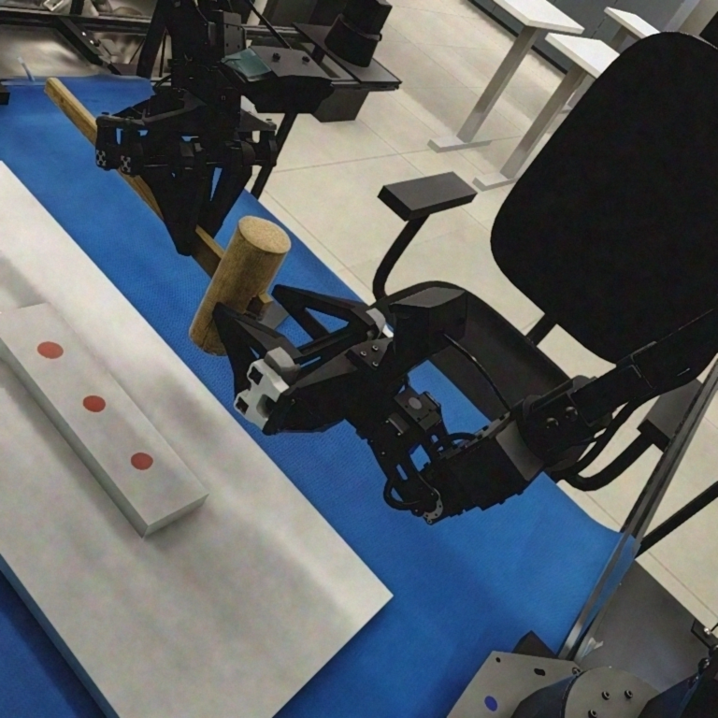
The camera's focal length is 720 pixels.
Of the surface at x=321, y=579 and the surface at x=678, y=651, the lower depth value goes to the surface at x=321, y=579.
Measured from the camera, the closer of the surface at x=348, y=486 and the surface at x=610, y=226 is the surface at x=348, y=486.
Comparing the surface at x=204, y=150 with the surface at x=9, y=190, the object at greater depth is the surface at x=9, y=190.
The depth of the surface at x=35, y=500 is 0.493 meters.
distance from the surface at x=348, y=486 to the surface at x=9, y=190 is roughly 0.438 meters
